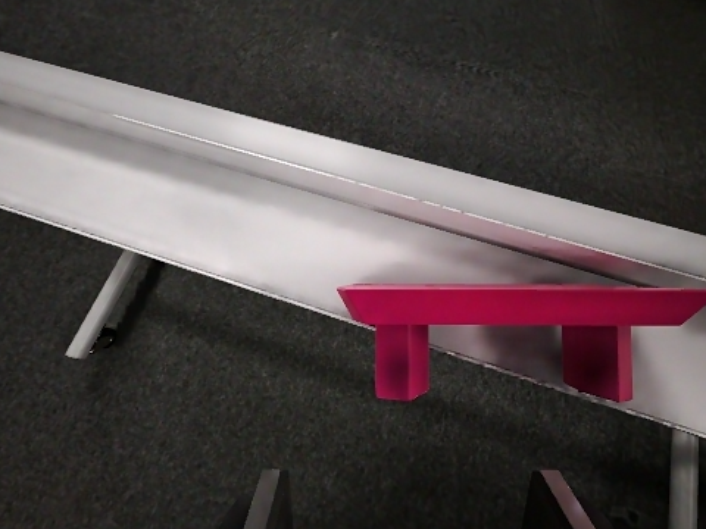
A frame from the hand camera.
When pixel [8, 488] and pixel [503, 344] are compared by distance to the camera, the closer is pixel [503, 344].
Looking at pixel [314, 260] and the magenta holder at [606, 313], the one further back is pixel [314, 260].
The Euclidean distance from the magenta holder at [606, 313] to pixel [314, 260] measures 143mm.
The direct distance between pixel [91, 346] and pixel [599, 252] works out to 958mm.
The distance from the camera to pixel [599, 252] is 172mm.
